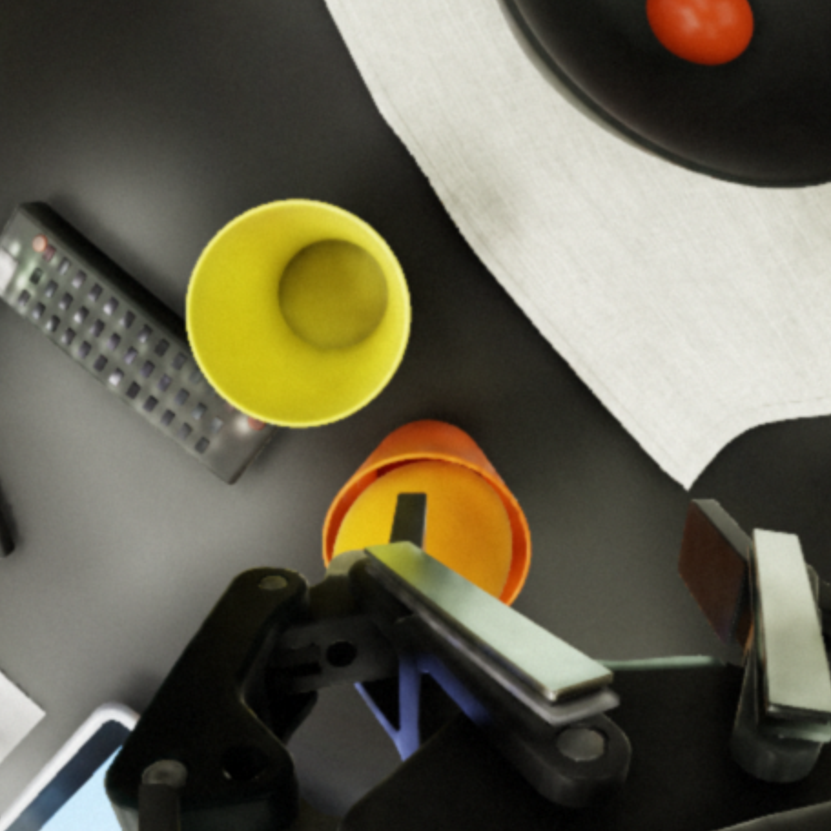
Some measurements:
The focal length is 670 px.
**Question:** Going 20 cm along the direction the fingers point: short of the black remote at pixel (53, 259) still?
(A) No
(B) Yes
**Answer:** (A)

**Question:** Please say distance from gripper finger tip until the small red fruit.
(A) 40.0 cm
(B) 19.6 cm
(C) 9.6 cm
**Answer:** (B)

**Question:** how far to strafe and how far to raise or lower to aim at the black remote at pixel (53, 259)
(A) left 20.9 cm; up 7.3 cm
(B) left 20.9 cm; down 7.3 cm
(C) right 20.9 cm; down 7.3 cm
(D) right 20.9 cm; up 7.3 cm
**Answer:** (A)

**Question:** What is the forward (approach-axis) distance from the jaw tips to the point at (436, 143)?
(A) 14.0 cm
(B) 8.8 cm
**Answer:** (A)

**Question:** Straight-line distance, gripper fingertips to the point at (108, 48)?
(A) 68.1 cm
(B) 29.6 cm
(C) 44.9 cm
**Answer:** (B)

**Question:** Is moving up or moving down in the wrist cam view what aims the gripper at the point at (436, 143)?
(A) down
(B) up
**Answer:** (B)

